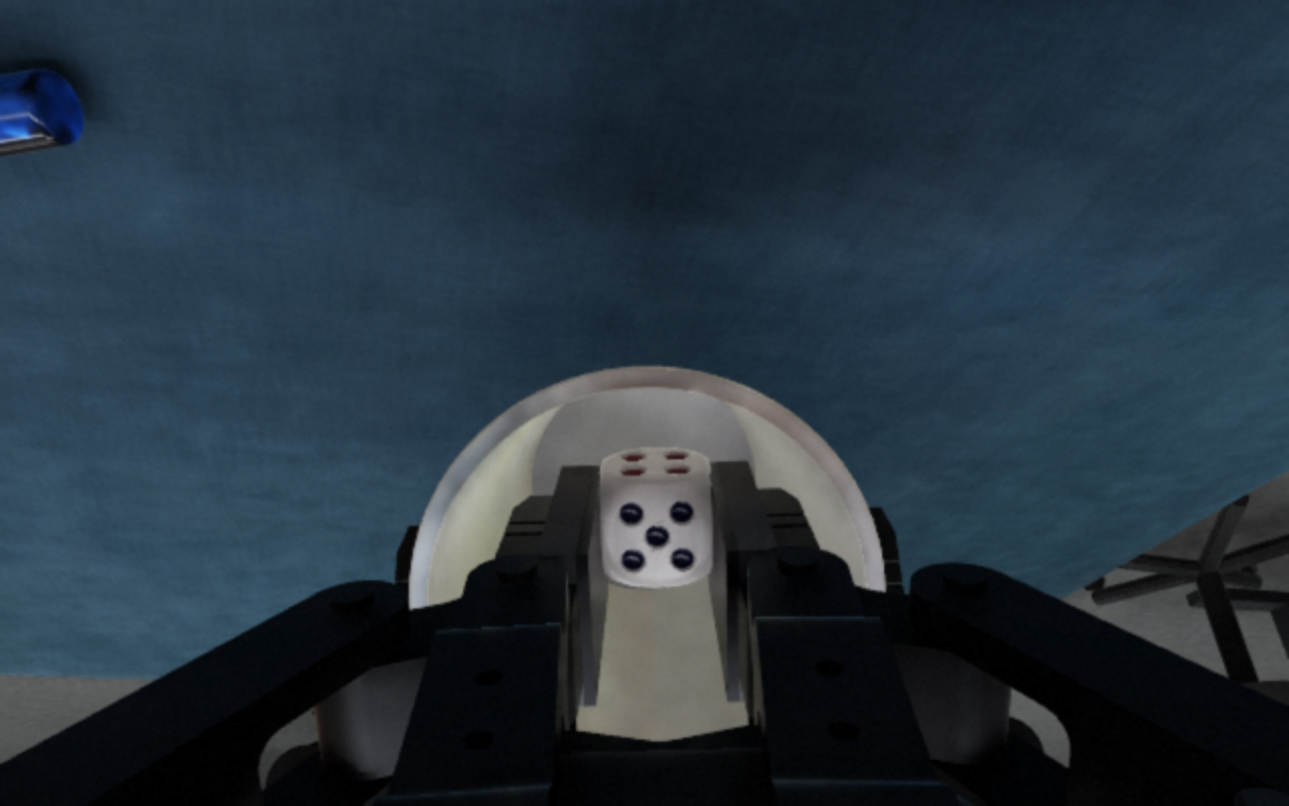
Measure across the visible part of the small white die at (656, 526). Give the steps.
Physical size ≈ 2.3 cm
Edges: (656, 447), (656, 586)
Apparent size = 586 - 447 = 139 px
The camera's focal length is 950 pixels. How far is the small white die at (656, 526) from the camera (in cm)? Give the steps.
Depth = focal length * physical size / apparent size = 950 * 2.3 / 139 = 15.7 cm
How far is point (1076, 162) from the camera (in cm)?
20.9
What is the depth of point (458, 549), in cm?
16.8
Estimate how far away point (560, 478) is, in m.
0.148
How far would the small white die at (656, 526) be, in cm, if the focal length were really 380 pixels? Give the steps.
Depth = focal length * physical size / apparent size = 380 * 2.3 / 139 = 6.3 cm
